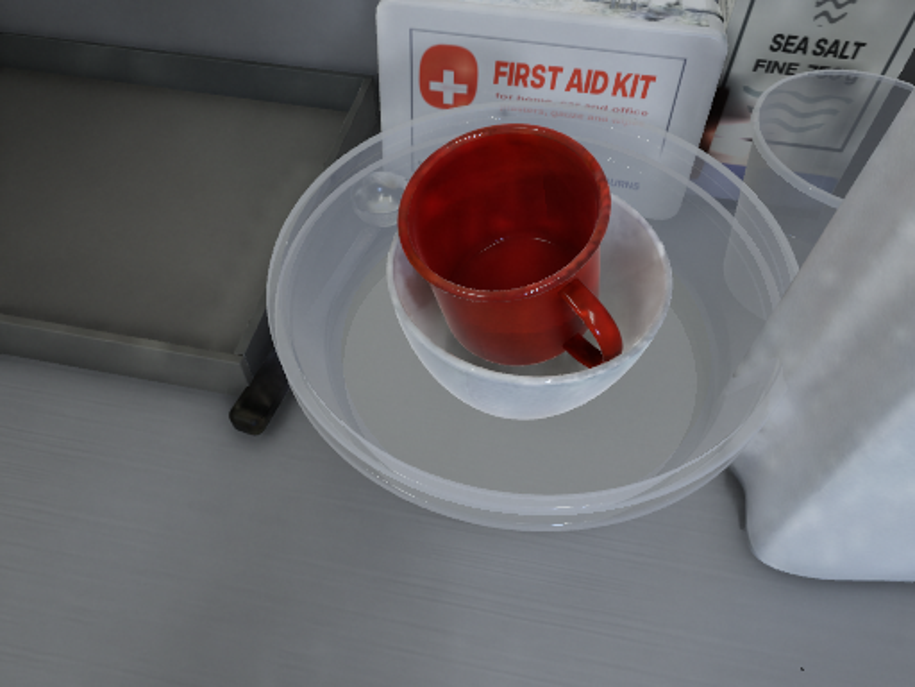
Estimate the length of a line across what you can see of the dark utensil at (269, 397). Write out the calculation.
Real size ≈ 1.9 cm
Endpoints: (250, 385), (280, 405)
Size in the image = √((280 - 250)² + (405 - 385)²) = 36 px
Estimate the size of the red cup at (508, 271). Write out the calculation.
Real size ≈ 11.2 cm
Endpoints: (496, 125), (517, 366)
Size in the image = √((517 - 496)² + (366 - 125)²) = 242 px
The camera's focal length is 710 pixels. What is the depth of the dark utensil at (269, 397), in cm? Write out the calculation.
Depth = focal length × real size / size in the image = 710 × 1.9 / 36 = 37.5 cm
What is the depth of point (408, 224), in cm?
30.7
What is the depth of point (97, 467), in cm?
37.4
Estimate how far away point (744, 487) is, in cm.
36.6
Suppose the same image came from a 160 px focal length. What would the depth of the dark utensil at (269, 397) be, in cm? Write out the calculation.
Depth = focal length × real size / size in the image = 160 × 1.9 / 36 = 8.4 cm
